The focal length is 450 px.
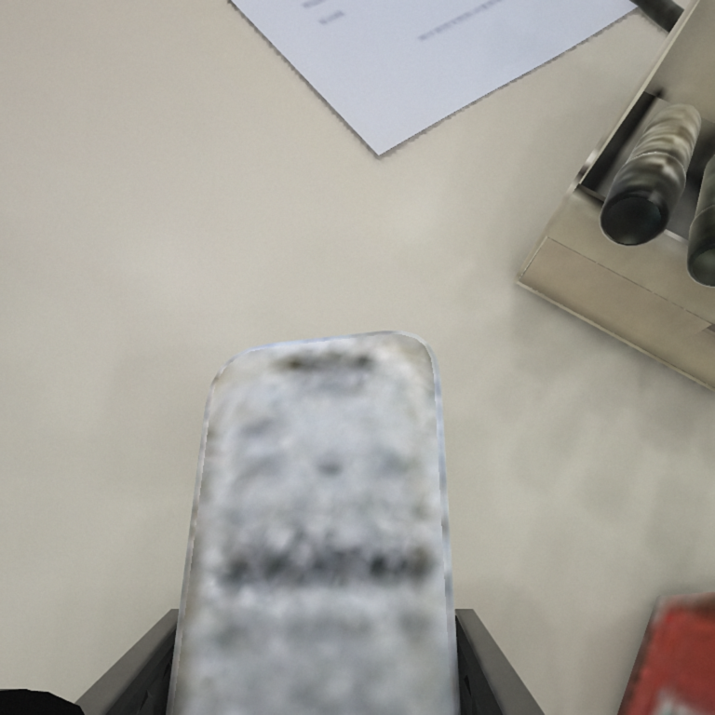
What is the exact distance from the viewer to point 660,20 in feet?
0.956

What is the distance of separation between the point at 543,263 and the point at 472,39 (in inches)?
7.07

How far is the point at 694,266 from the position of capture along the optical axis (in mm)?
140

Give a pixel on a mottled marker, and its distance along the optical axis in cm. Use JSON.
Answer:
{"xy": [666, 146], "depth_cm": 15.7}

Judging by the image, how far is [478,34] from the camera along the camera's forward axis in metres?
0.290

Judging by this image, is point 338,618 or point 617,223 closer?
point 338,618

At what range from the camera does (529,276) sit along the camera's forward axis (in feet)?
0.708

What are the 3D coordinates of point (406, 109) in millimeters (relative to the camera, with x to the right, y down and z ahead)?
(28, -145, 264)

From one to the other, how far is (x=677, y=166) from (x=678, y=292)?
0.053 m

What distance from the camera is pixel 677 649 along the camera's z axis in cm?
15.3

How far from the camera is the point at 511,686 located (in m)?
0.069

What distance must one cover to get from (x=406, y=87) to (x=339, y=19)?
0.243ft

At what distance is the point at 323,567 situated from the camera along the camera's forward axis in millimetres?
84

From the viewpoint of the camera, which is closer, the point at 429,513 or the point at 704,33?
the point at 429,513

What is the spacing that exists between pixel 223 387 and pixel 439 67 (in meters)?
0.271

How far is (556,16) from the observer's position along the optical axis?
29.6 centimetres

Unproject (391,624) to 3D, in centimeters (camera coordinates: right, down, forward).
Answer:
(0.6, 4.7, 8.1)

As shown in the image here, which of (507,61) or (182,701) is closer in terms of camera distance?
(182,701)

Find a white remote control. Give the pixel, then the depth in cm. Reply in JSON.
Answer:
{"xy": [360, 500], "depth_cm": 8.8}
